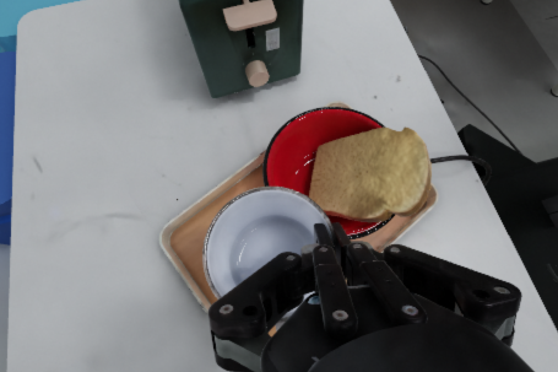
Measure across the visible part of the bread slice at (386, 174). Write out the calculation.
Actual span: about 13.3 cm
Opposite edges: (311, 178), (431, 172)
Span in the image = sqrt((431 - 311)^2 + (178 - 172)^2) = 120 px
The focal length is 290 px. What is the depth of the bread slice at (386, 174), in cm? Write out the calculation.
Distance from the camera = focal length * actual span / span in the image = 290 * 13.3 / 120 = 32.1 cm
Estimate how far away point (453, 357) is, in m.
0.06
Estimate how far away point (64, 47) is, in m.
0.46
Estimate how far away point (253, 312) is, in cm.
12.0
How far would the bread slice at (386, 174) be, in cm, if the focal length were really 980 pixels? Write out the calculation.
Distance from the camera = focal length * actual span / span in the image = 980 * 13.3 / 120 = 108.6 cm
